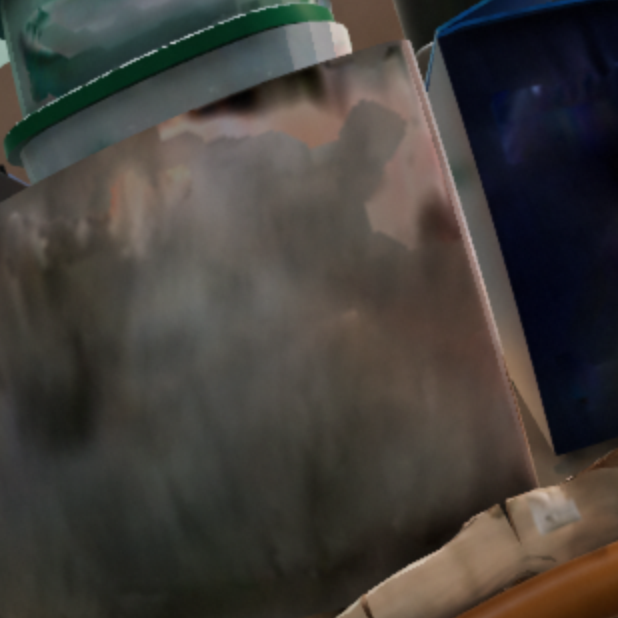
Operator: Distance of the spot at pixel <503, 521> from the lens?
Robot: about 3 in
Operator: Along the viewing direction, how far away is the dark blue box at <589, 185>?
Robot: about 5 in
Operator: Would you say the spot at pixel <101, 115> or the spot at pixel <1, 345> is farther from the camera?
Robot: the spot at pixel <101, 115>
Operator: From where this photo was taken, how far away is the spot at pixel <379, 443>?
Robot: about 4 in
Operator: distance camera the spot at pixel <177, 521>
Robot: about 4 in
